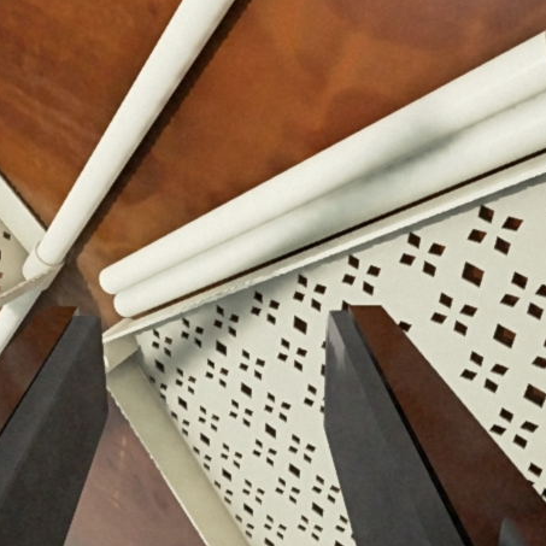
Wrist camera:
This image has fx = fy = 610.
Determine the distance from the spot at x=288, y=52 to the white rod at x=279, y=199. 0.055 m.
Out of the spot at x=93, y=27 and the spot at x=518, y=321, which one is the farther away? The spot at x=93, y=27.
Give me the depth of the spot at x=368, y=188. 0.225 m.
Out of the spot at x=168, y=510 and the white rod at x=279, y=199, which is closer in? The white rod at x=279, y=199.
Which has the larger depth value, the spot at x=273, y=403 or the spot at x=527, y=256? The spot at x=273, y=403.
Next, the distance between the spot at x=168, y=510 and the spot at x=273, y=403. 0.185 m.
